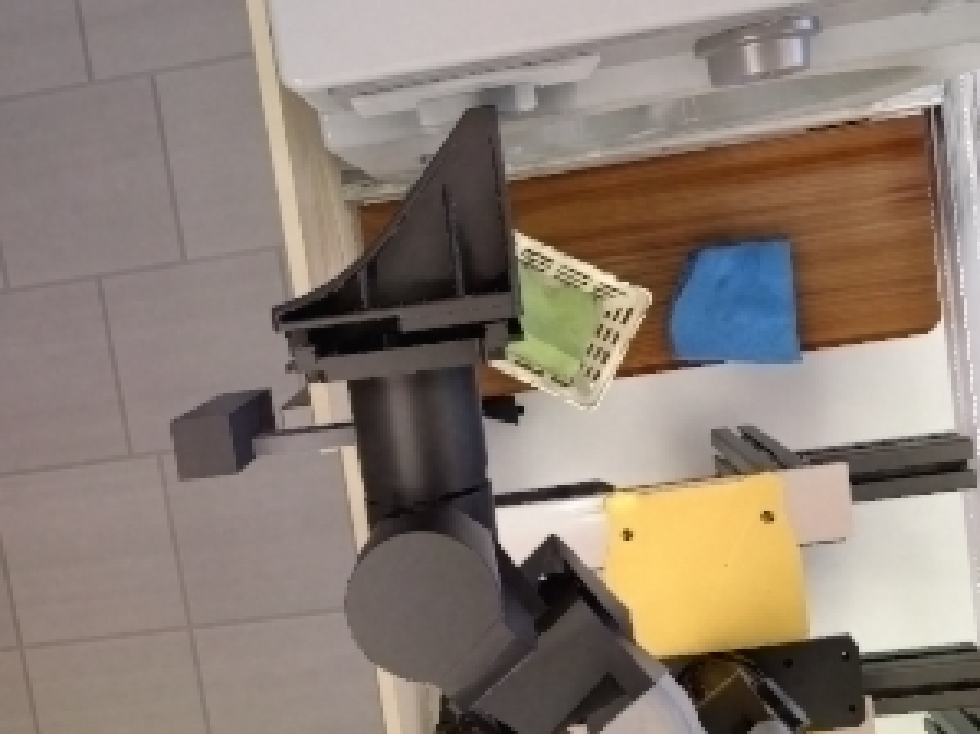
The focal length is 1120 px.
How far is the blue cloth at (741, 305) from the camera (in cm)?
84.9
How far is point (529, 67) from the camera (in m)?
0.448
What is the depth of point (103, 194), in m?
1.825
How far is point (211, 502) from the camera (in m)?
1.876
